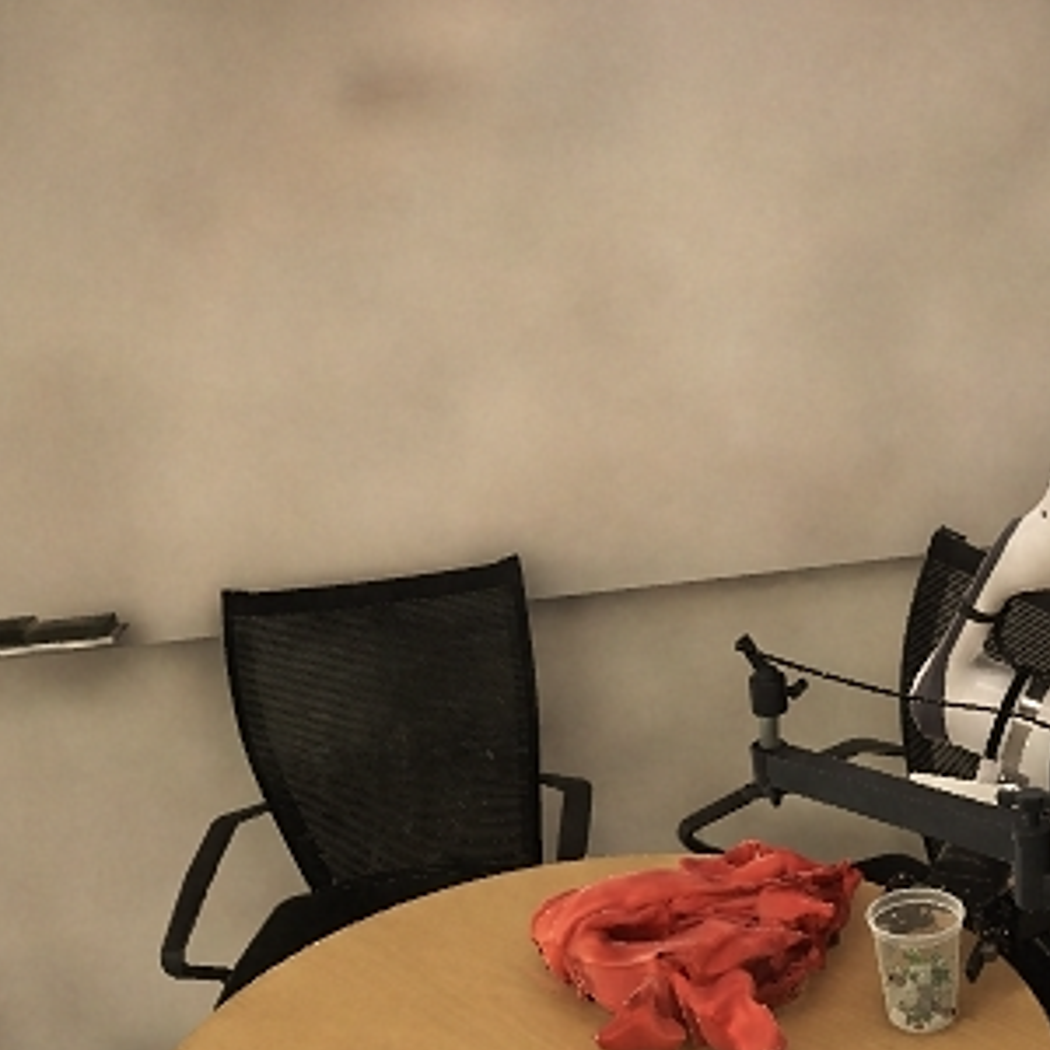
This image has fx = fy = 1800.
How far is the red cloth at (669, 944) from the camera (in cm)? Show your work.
Actual span ≈ 30.2 cm
Endpoints: (532, 923), (821, 969)
Span in pixels = sqrt((821 - 532)^2 + (969 - 923)^2) = 293 px
Distance from the camera = focal length * actual span / span in pixels = 1800 * 30.2 / 293 = 185.5 cm
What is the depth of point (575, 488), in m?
2.527
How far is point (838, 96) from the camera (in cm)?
227.8
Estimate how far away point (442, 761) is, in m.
2.620
